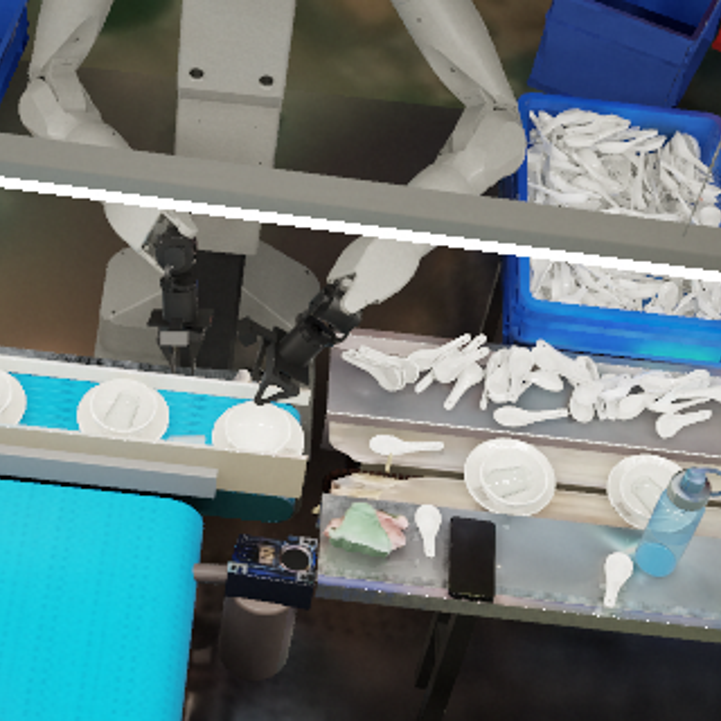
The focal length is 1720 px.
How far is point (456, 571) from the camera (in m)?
2.816
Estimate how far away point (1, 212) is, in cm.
446.8
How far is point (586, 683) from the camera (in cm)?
369.4
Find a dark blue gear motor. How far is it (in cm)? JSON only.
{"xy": [262, 620], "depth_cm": 284.0}
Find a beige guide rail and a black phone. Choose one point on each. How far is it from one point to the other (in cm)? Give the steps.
Beige guide rail: pixel (271, 476), depth ≈ 285.9 cm
Black phone: pixel (463, 577), depth ≈ 280.8 cm
Difference across the image ≈ 35.0 cm
Depth difference = 285.9 - 280.8 = 5.1 cm
Total distance = √(difference across the image² + depth difference²) = √(35.0² + 5.1²) = 35.4 cm
